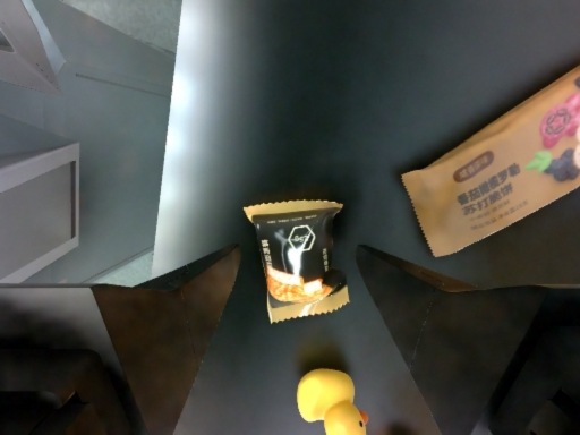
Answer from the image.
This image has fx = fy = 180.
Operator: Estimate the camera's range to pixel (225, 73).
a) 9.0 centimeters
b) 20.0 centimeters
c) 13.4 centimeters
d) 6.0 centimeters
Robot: a)
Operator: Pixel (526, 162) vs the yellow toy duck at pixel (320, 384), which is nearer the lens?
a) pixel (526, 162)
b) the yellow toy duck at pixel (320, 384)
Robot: a)
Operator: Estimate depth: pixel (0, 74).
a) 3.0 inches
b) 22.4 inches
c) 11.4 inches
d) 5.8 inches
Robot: d)
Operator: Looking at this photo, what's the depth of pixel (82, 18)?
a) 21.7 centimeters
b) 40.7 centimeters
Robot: a)
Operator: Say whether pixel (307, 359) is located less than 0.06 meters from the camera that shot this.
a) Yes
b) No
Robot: b)
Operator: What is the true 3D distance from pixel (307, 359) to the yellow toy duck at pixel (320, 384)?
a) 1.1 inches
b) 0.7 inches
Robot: b)
